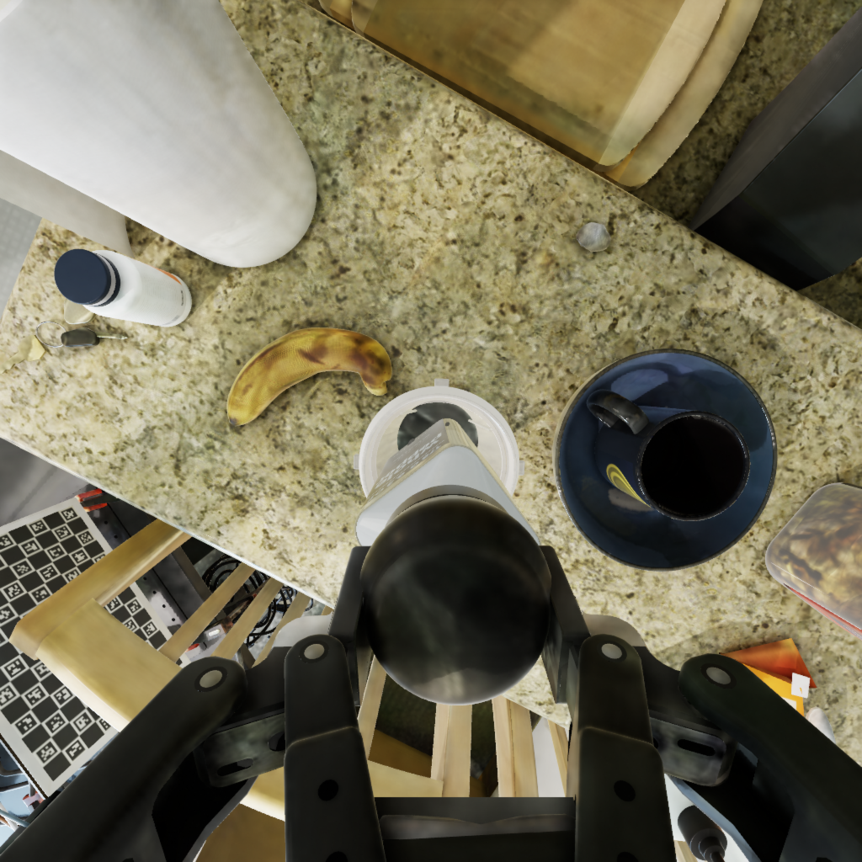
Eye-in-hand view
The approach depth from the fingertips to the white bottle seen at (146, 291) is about 26 cm.
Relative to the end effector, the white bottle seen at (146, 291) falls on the left.
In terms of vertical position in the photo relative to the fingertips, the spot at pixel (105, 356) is further up.
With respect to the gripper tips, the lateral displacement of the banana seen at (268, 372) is 15 cm to the left.
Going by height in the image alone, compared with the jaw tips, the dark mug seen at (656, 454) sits higher.
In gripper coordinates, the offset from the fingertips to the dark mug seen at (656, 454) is 21 cm to the right, 7 cm down and 28 cm forward.
